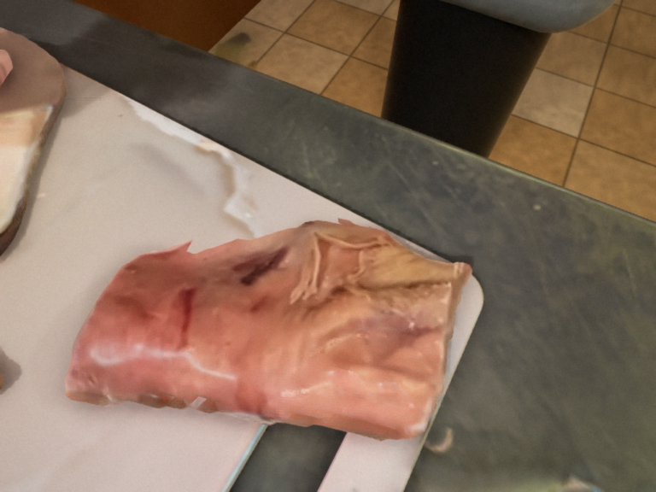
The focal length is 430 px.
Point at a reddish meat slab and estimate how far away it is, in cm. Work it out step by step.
Location: (348, 329)
Edge pixels: (99, 296), (449, 341)
Span in pixels = √((449 - 99)² + (341 - 296)²) = 353 px
Actual span ≈ 14.6 cm
Depth = focal length × actual span / span in pixels = 430 × 14.6 / 353 = 17.8 cm
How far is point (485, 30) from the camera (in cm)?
31.6
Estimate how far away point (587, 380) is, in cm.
20.1
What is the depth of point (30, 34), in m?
0.314
